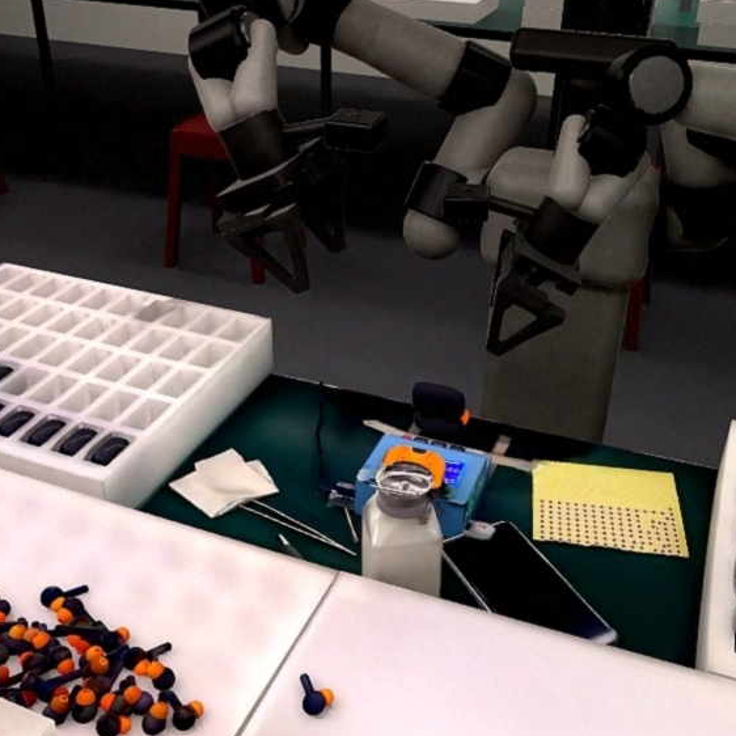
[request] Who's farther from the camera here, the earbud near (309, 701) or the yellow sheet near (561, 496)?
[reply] The yellow sheet.
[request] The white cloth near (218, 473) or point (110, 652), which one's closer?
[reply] Point (110, 652).
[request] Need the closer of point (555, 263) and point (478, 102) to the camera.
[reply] Point (555, 263).
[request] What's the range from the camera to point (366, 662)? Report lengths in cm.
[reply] Around 65.0 centimeters.
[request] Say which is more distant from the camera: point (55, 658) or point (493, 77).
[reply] Point (493, 77).
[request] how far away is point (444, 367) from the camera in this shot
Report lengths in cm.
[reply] Around 261.2 centimeters.
